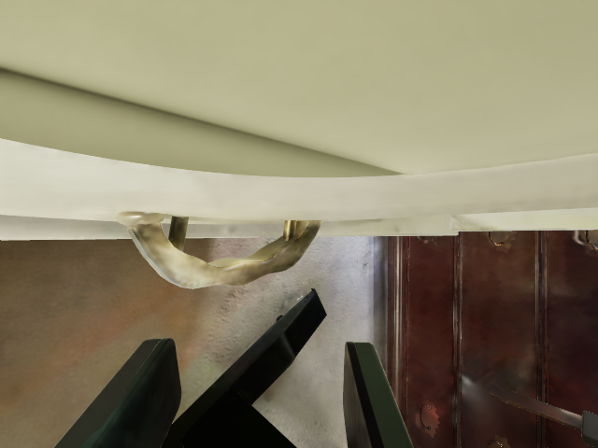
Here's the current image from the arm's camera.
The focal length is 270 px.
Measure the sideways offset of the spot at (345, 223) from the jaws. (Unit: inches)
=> Roughly 1.3 inches right.
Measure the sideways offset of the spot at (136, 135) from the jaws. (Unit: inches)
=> Roughly 1.5 inches left.
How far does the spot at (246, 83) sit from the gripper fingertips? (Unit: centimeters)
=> Around 7.6 centimeters to the spot at (246, 83).
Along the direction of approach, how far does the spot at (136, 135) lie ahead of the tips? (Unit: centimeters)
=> That'd be 2.1 centimeters.
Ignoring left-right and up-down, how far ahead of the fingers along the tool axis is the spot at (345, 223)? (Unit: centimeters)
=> 7.3 centimeters forward.
